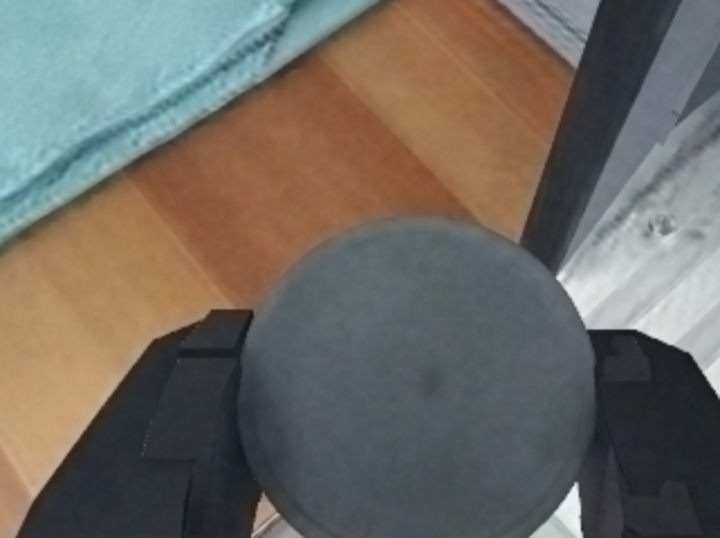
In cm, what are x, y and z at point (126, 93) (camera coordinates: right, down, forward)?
(-5.9, -4.6, 22.7)

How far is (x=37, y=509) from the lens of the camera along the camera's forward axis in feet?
0.289

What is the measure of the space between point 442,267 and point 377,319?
10 millimetres

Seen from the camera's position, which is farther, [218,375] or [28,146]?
[28,146]

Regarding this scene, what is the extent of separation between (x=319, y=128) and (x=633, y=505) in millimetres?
162

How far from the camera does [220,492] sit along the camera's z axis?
0.096 m

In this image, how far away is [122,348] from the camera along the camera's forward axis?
21.3 cm

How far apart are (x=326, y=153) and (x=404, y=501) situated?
14.1cm

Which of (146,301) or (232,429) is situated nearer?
(232,429)

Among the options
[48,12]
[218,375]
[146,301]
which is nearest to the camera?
[218,375]

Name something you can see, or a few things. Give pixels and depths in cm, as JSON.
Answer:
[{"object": "light blue towel", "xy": [45, 16], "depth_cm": 23.7}]

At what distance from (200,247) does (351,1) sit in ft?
0.262

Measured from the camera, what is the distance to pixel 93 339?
21.4 cm

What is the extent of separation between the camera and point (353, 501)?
100mm

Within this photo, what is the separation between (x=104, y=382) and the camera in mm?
211

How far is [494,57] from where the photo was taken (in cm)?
23.4

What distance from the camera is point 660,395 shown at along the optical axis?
0.097 meters

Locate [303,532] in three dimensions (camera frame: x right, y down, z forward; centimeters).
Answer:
(-0.6, 2.9, 9.9)
